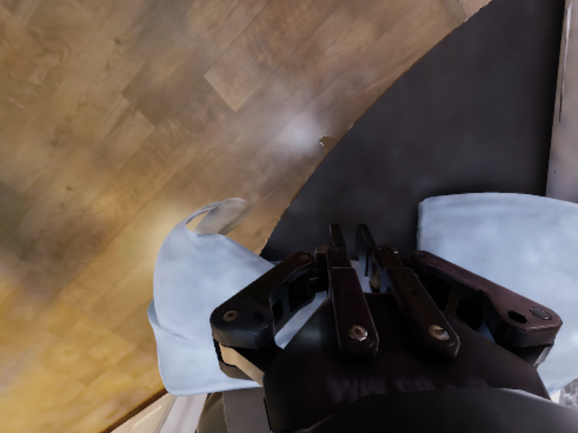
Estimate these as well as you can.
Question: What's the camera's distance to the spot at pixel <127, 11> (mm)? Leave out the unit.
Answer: 782

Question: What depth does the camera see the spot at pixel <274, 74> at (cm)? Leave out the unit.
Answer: 79.2

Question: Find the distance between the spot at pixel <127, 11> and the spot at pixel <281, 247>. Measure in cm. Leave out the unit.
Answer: 101.5

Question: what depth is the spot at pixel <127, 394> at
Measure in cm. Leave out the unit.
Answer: 149.7

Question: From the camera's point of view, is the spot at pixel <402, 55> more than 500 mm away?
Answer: Yes

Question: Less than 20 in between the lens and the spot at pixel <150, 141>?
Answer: No

